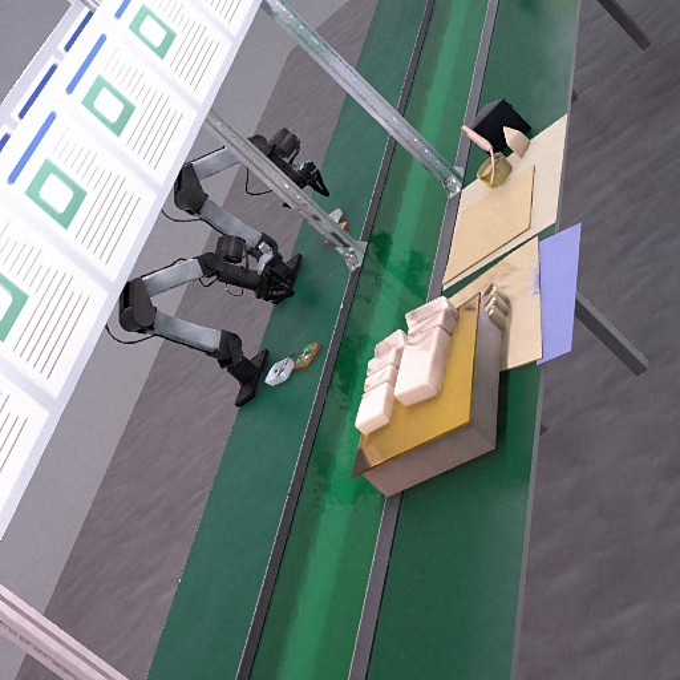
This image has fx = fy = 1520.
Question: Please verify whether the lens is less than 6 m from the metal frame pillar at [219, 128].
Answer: Yes.

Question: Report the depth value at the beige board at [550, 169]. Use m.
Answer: 3.54 m, roughly.

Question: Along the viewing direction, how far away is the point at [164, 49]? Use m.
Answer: The point at [164, 49] sits about 3.23 m away.

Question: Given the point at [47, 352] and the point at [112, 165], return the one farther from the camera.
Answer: I'd go with the point at [112, 165].

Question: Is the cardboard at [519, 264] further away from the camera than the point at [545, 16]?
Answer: No.

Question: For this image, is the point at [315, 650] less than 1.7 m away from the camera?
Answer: No.

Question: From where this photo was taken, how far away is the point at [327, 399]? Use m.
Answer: The camera is 3.61 m from the point at [327, 399].

